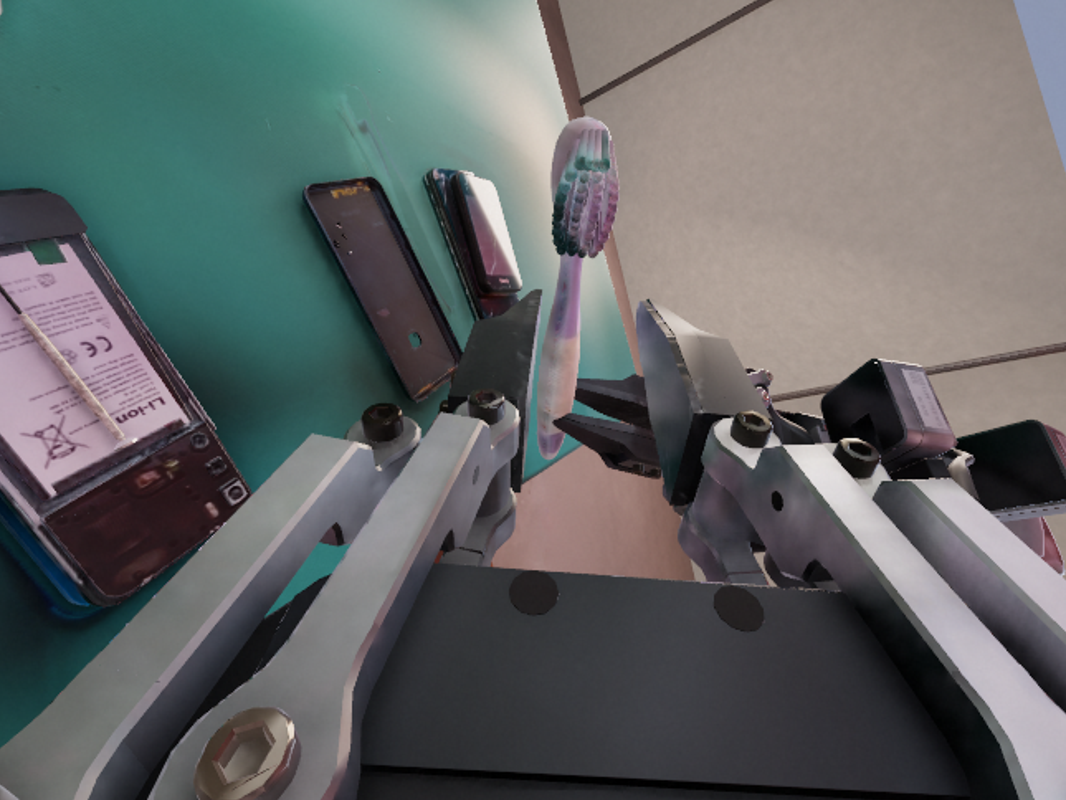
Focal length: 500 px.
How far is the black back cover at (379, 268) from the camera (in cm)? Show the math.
Actual span: about 17.4 cm
Edge pixels: (336, 180), (439, 387)
Span in the image = sqrt((439 - 336)^2 + (387 - 180)^2) = 231 px
Distance from the camera = focal length * actual span / span in the image = 500 * 17.4 / 231 = 37.7 cm
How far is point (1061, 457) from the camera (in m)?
0.235
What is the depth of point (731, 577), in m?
0.071
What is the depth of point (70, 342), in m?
0.209
